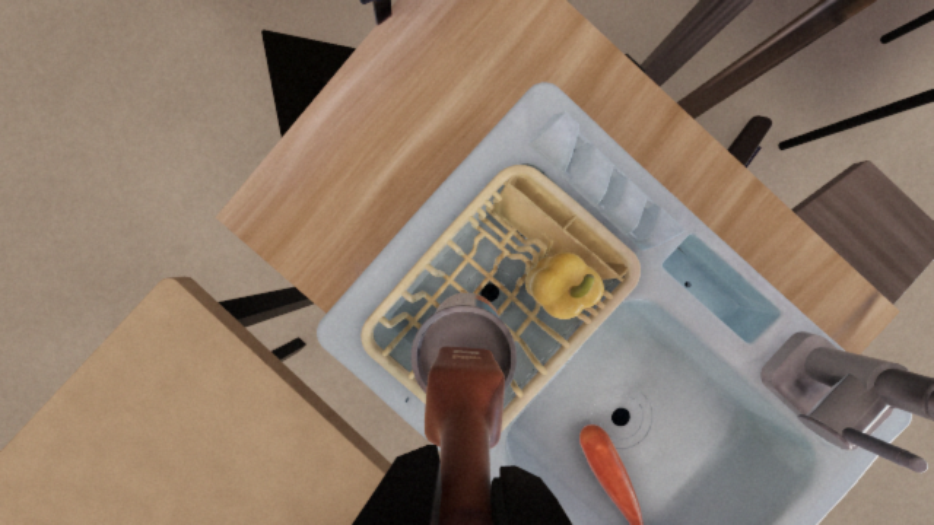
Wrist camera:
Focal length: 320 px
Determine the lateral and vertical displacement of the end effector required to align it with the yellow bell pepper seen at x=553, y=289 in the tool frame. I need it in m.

0.059 m to the right / 0.043 m up

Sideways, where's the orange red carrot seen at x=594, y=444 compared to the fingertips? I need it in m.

0.110 m to the right

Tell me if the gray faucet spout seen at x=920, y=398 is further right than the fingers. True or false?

true

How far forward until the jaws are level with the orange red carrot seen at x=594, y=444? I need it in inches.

7.0 in

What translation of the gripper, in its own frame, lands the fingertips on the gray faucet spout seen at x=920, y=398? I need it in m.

0.247 m to the right / 0.011 m down / 0.081 m forward

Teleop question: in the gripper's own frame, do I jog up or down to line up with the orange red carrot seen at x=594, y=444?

down

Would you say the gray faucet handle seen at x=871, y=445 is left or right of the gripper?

right

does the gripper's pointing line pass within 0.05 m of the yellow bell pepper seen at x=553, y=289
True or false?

false

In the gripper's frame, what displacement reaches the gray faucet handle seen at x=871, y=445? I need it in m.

0.225 m to the right / 0.038 m down / 0.082 m forward

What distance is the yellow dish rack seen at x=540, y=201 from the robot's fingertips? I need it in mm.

207 mm

